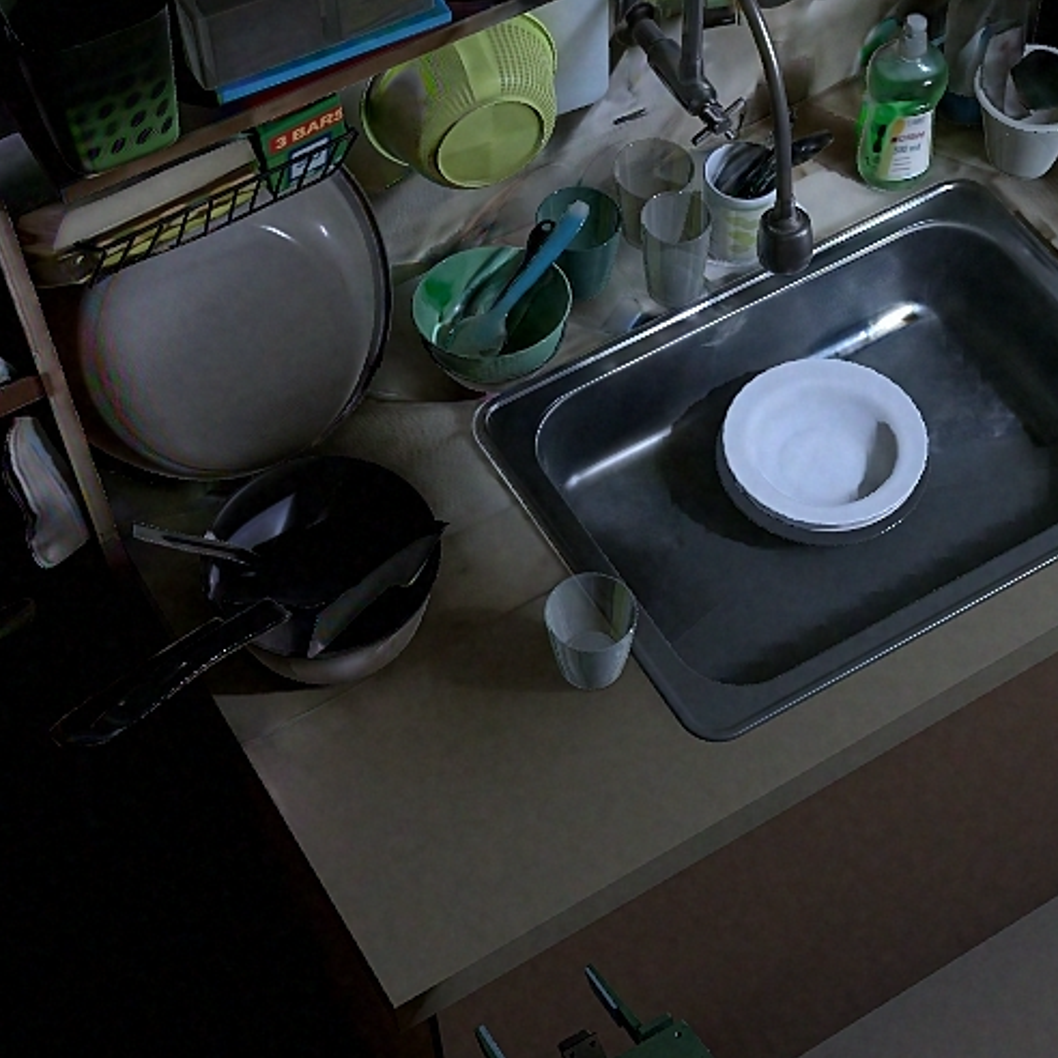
Is the white scalloped bowl at (x=863, y=465) small enough across to fit a 0.09 m opening?
No.

The green basket at (x=76, y=89) — depth?
1.53 m.

Estimate the camera's range to the white scalloped bowl at (x=863, y=465).
2.22 m.

Please identify which of the clear drinking glass at (x=592, y=656) and the translucent box at (x=267, y=13) is nearest the camera.
The translucent box.

